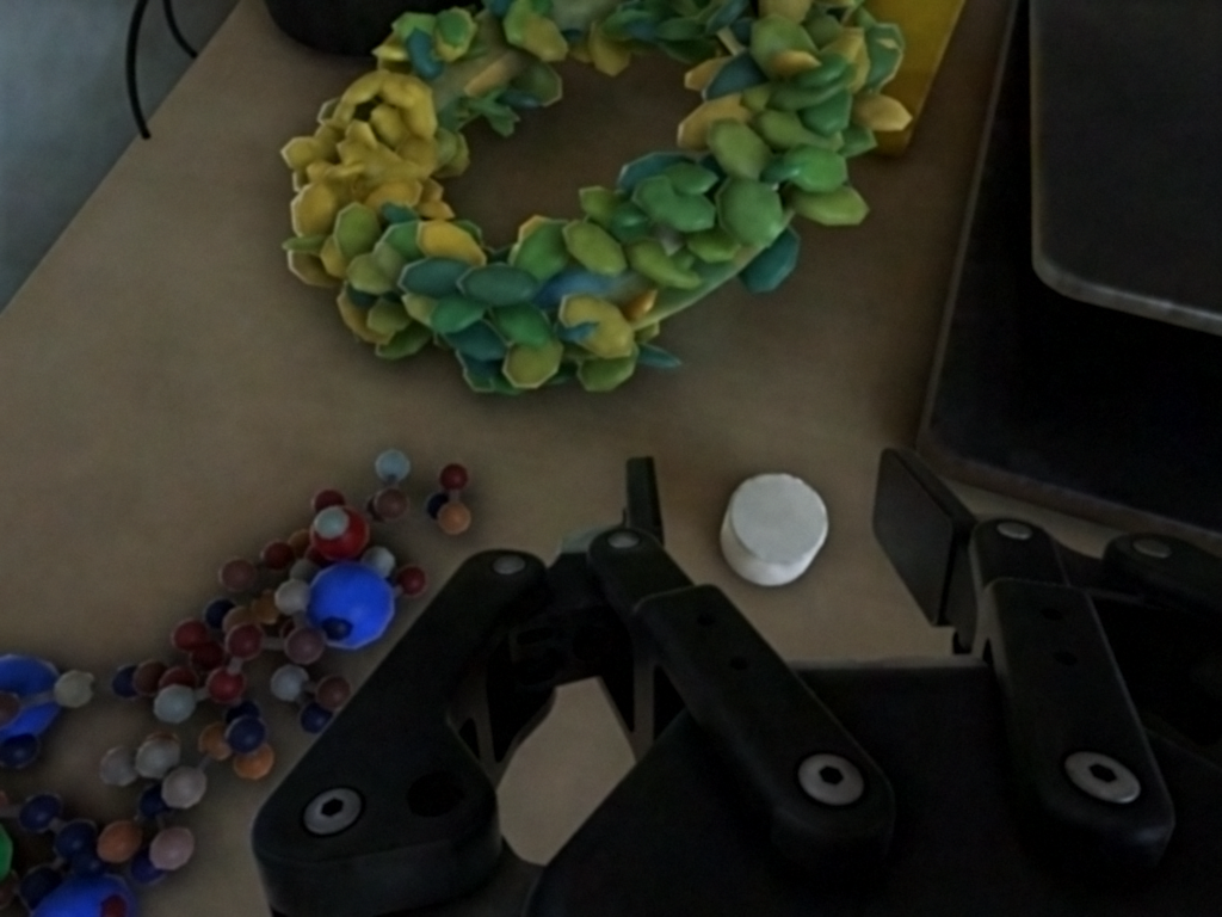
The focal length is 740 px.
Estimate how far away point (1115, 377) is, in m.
0.217
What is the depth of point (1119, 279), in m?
0.154
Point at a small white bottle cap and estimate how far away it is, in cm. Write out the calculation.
Position in the image: (760, 534)
Endpoints: (747, 578), (797, 478)
Size in pixels = sqrt((797 - 747)**2 + (578 - 478)**2) = 112 px
True size ~ 3.1 cm
Depth = focal length * true size / size in pixels = 740 * 3.1 / 112 = 20.5 cm
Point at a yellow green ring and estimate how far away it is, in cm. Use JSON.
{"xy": [643, 264], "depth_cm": 19.0}
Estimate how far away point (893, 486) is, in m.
0.156
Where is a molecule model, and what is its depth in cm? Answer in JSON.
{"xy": [322, 585], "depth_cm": 18.5}
